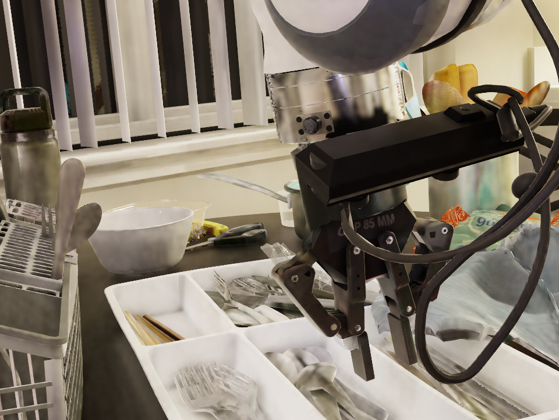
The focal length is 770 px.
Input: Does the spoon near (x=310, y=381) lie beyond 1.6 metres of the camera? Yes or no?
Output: No.
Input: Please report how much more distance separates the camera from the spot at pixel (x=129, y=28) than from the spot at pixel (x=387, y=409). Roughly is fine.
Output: Around 0.94 metres, I think.
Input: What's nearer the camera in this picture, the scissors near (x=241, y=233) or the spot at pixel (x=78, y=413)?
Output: The spot at pixel (x=78, y=413), it seems.
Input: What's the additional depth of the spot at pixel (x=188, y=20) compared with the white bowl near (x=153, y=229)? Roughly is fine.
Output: Depth difference is 0.51 metres.
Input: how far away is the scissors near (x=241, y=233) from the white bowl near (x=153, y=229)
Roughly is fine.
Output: It's about 0.25 metres.
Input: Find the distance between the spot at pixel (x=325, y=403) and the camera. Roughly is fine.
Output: About 0.64 metres.
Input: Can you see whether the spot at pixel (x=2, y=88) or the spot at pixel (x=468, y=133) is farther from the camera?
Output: The spot at pixel (x=2, y=88), by depth.
